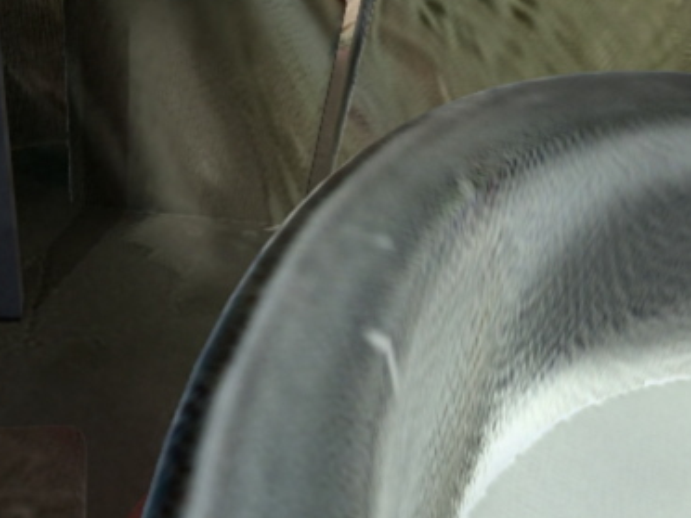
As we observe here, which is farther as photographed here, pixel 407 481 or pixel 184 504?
pixel 407 481

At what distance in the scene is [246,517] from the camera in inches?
3.70

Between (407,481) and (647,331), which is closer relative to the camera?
(407,481)

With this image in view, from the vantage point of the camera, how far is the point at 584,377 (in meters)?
0.273

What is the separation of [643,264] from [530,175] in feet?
0.278

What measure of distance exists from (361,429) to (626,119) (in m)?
0.162

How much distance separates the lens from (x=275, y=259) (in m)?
0.138

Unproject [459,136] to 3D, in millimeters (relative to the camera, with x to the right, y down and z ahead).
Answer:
(27, -29, 195)

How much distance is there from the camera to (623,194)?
0.811 feet

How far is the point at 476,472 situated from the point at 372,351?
4.70 inches

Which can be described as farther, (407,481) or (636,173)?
(636,173)

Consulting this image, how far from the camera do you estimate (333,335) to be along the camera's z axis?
0.412 feet

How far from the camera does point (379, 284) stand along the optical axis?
141mm

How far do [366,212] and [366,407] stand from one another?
5.0cm

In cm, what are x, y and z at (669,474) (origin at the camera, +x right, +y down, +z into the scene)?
(10.8, 7.2, 27.0)

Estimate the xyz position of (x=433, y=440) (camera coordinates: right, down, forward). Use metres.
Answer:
(0.020, 0.041, 0.181)

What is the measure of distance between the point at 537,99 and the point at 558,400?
0.100 m

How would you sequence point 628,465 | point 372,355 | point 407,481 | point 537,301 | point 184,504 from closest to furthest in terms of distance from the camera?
point 184,504, point 372,355, point 407,481, point 537,301, point 628,465

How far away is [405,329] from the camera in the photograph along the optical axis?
0.141 m

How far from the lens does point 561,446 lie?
267mm

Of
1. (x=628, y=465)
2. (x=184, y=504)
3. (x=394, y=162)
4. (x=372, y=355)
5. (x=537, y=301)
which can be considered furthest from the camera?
(x=628, y=465)

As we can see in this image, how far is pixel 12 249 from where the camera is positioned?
1.039 metres
